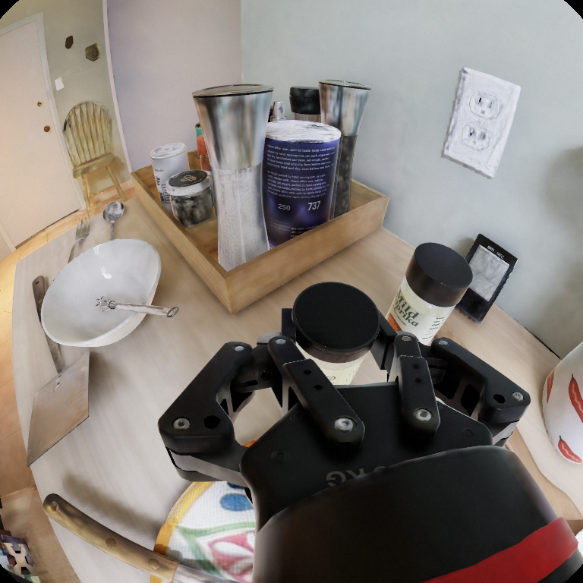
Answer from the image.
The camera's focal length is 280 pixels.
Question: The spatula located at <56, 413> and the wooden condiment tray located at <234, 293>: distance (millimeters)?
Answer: about 195mm

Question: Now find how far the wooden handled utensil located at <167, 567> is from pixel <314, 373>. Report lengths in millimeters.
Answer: about 170mm

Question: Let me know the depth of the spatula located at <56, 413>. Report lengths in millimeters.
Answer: about 145mm

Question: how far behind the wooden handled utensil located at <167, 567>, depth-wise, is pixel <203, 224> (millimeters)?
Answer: about 198mm

